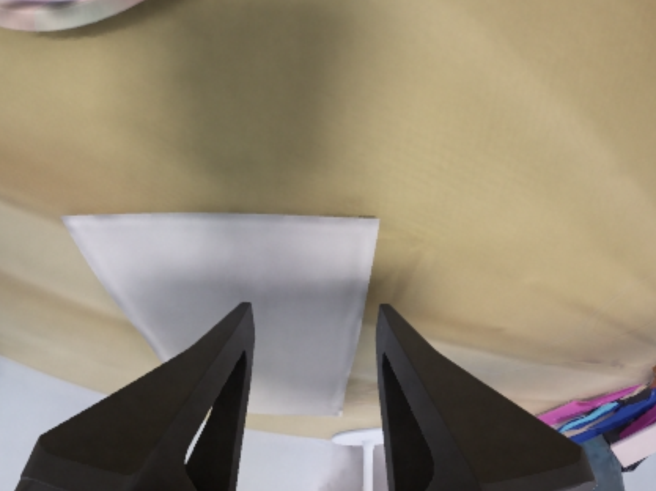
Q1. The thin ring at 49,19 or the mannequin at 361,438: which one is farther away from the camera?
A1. The mannequin

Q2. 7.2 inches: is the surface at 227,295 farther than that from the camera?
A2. No

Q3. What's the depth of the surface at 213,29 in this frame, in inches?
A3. 2.3 inches

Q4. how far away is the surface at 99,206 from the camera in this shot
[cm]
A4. 9.3 centimetres

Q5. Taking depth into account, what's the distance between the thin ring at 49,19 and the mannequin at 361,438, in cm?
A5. 32.0 centimetres

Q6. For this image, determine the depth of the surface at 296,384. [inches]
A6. 7.4 inches

